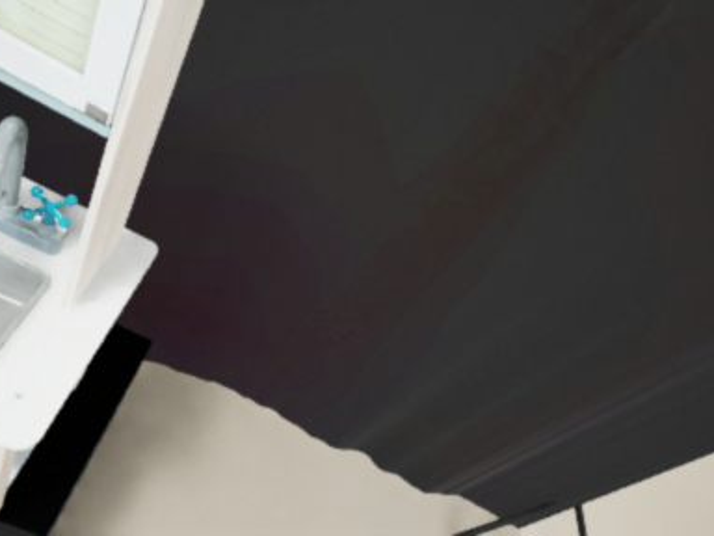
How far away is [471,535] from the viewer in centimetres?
158.9

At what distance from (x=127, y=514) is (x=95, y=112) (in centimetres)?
109.3

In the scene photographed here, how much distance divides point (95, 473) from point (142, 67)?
1133mm

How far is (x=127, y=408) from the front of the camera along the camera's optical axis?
133.8 centimetres

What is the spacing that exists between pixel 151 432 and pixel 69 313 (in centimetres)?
87.2

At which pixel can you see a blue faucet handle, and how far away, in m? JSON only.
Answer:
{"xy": [71, 201], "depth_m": 0.584}

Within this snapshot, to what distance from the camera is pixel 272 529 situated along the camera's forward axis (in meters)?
1.351

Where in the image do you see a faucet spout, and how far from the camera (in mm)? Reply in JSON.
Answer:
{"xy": [10, 129], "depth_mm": 468}

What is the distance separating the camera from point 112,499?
3.933 ft

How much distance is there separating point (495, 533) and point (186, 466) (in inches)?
39.31

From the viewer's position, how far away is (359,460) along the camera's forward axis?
1.611m

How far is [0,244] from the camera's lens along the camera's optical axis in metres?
0.576

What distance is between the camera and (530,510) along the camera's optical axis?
161.3 centimetres

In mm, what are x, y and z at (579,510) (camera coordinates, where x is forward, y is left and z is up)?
(1635, -655, -720)

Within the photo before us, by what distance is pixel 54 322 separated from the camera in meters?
0.556

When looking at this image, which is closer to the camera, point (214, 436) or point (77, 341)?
point (77, 341)

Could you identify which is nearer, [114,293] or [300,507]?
[114,293]

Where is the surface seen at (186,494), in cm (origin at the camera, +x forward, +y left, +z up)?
(129.2, 41.6, -55.1)
